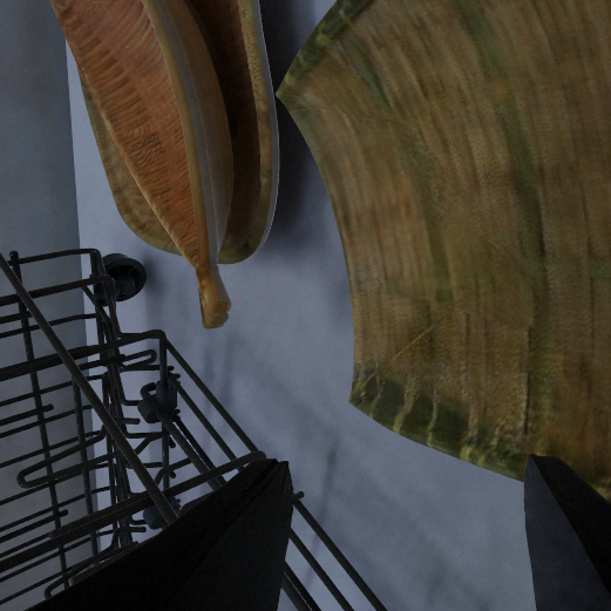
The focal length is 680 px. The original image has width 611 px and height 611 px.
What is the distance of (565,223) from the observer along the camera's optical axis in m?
0.191

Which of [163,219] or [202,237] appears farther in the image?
[163,219]

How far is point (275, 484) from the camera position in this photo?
111 mm

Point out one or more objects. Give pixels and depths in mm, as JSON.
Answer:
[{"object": "wire dish rack", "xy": [123, 273], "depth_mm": 505}]

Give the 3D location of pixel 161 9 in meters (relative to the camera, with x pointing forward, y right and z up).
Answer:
(0.287, -0.056, 0.119)

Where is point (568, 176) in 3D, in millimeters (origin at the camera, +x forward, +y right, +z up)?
(187, 76, 38)

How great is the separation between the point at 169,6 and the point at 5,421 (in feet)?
1.124

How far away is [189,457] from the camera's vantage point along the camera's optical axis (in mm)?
402

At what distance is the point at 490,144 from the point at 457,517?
0.161m

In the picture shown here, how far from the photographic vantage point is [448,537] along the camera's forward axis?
0.959 feet

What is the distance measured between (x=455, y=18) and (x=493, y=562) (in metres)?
0.208

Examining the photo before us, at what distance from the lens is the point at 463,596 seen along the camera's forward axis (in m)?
0.293

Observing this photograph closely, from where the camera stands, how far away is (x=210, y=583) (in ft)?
0.262

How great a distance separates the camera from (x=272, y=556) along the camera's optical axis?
0.360 ft

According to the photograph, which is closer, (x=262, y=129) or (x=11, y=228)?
(x=262, y=129)

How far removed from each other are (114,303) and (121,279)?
0.047 meters

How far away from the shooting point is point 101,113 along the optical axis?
38.5cm
